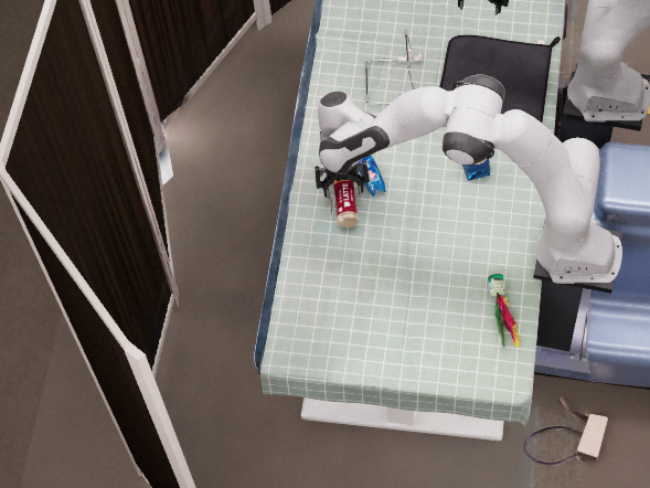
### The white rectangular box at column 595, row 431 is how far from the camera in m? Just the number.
4.57

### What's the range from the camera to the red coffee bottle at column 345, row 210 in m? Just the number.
4.09

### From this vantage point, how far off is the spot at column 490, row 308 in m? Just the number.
4.00

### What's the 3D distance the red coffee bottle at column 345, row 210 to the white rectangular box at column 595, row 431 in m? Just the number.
1.08

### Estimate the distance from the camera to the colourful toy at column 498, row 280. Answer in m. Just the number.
4.00

